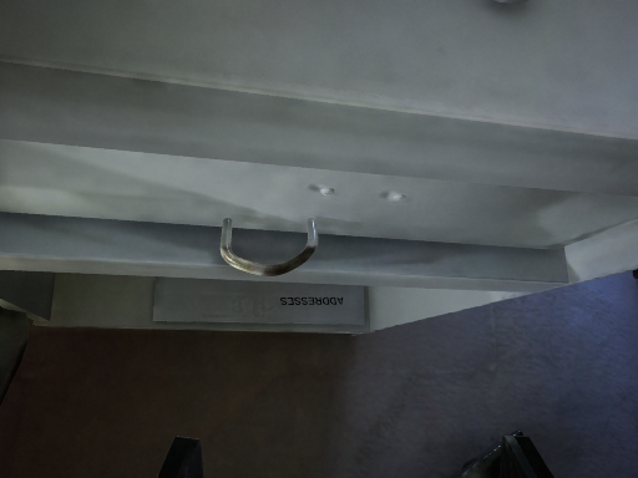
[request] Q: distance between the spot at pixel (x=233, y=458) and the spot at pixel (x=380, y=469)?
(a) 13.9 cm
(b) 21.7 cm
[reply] (b) 21.7 cm
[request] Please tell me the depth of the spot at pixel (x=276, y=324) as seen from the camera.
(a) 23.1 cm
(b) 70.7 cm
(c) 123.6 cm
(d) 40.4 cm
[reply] (b) 70.7 cm
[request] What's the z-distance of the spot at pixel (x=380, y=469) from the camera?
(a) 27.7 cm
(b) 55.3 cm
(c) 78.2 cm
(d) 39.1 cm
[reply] (c) 78.2 cm
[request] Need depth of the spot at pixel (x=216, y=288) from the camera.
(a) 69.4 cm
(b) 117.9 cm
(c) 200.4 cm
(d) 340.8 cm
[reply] (a) 69.4 cm
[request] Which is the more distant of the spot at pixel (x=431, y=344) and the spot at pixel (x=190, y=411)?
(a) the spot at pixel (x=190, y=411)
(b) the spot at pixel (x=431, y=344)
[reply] (b) the spot at pixel (x=431, y=344)
